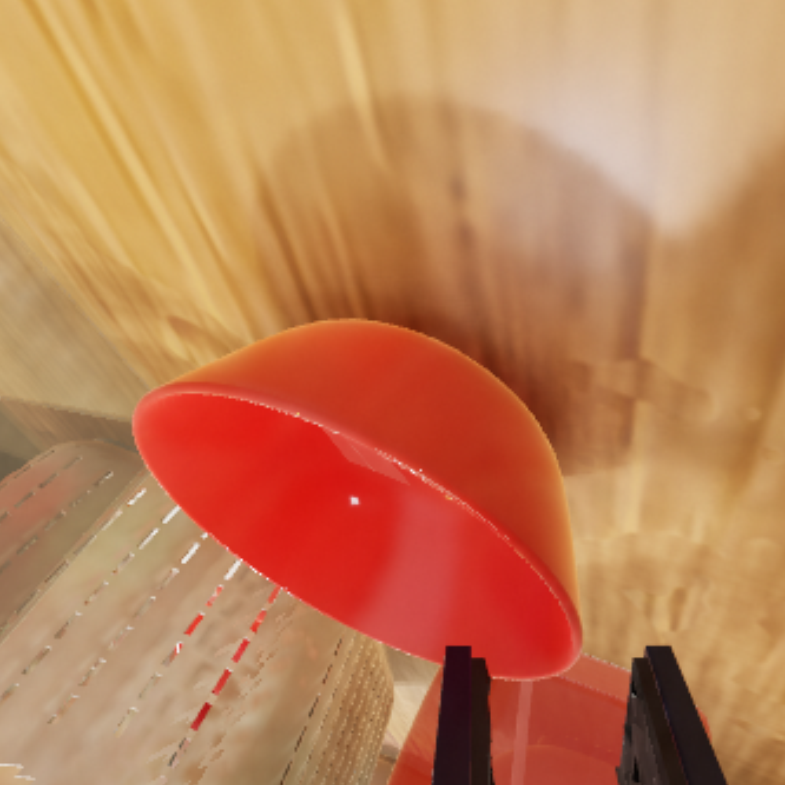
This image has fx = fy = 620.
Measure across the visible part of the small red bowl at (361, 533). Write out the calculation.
Real size ≈ 6.4 cm
Edge pixels: (199, 367), (579, 595)
Size in the image = √((579 − 199)² + (595 − 367)²) = 443 px
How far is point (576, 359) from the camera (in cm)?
10.9
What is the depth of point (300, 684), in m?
0.190
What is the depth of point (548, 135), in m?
0.083
